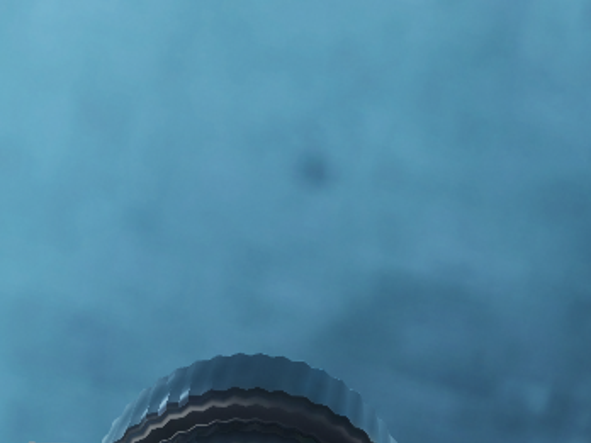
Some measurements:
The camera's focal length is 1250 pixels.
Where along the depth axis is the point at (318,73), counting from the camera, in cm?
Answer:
Around 22.9 centimeters.
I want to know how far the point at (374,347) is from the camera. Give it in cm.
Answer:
23.9 centimeters or so.
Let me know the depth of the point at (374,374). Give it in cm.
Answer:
Maybe 24.0 centimeters.
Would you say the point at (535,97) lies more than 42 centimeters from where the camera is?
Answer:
no
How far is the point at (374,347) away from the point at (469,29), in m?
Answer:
I'd say 0.062 meters.
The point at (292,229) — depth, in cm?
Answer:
Somewhere near 23.4 centimeters.
